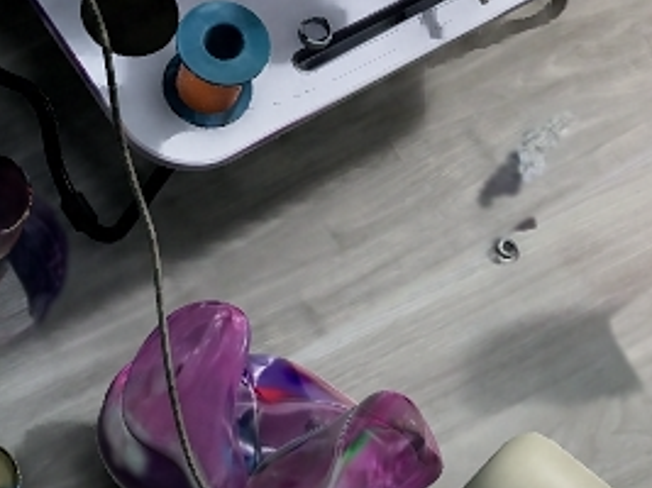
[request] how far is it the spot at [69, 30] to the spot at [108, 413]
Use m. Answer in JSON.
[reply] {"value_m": 0.32}
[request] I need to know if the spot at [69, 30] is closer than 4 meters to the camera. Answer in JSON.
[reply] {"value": true}
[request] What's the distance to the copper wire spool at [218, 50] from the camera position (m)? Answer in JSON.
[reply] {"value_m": 1.76}
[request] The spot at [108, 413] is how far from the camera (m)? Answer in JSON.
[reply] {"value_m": 1.84}
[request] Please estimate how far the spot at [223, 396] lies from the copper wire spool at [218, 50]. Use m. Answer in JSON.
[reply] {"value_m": 0.29}
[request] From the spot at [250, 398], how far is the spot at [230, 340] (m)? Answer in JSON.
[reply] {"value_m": 0.05}
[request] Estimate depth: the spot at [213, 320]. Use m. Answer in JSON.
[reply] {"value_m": 1.85}
